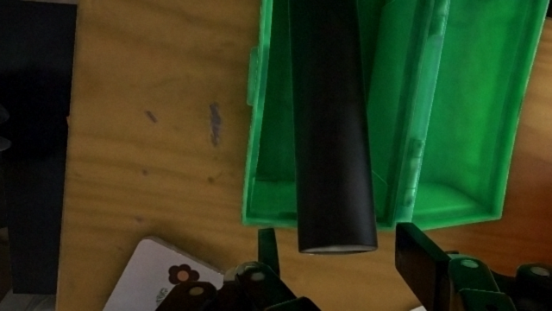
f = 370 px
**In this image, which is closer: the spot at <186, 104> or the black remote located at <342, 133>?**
the black remote located at <342, 133>

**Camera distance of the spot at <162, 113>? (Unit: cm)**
about 22.9 centimetres

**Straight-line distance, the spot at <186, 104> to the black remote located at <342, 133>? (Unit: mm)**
about 102 millimetres

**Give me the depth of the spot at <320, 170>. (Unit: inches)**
about 6.9 inches

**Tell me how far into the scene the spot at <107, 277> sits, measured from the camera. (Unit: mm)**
about 248 millimetres

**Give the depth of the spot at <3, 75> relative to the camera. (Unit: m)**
about 0.726 metres

